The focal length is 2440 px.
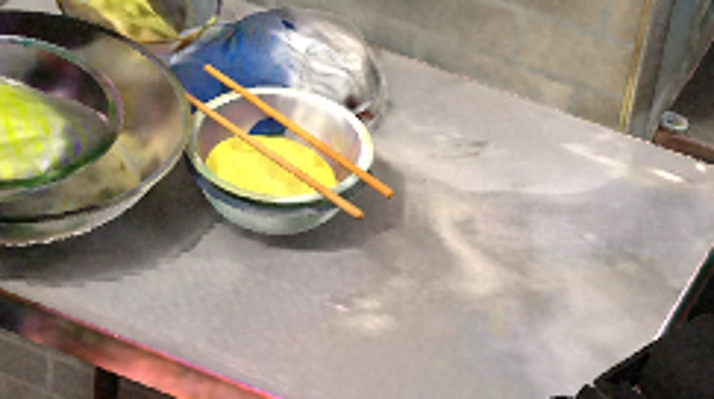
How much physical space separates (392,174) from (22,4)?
43.6cm

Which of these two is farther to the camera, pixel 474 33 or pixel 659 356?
pixel 474 33

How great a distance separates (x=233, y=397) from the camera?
204.2cm

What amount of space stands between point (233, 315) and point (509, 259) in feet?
0.879

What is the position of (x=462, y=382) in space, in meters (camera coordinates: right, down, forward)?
(0.089, 0.155, 2.061)

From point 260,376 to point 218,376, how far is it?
34mm

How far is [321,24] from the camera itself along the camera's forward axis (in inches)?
93.75

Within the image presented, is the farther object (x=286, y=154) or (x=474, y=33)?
(x=474, y=33)

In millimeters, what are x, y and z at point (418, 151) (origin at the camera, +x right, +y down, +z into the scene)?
(58, -46, 2315)

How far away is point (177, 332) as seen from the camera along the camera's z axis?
6.800ft

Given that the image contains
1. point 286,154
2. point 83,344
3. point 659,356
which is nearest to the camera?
point 659,356

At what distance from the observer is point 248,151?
7.323 ft

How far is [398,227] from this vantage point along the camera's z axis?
222.0cm

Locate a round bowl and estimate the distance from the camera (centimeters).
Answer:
(286, 224), 216.0 centimeters

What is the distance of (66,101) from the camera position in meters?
2.113

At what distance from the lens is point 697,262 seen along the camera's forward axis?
2226mm

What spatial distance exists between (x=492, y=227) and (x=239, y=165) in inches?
9.37

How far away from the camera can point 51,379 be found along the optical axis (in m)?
2.921
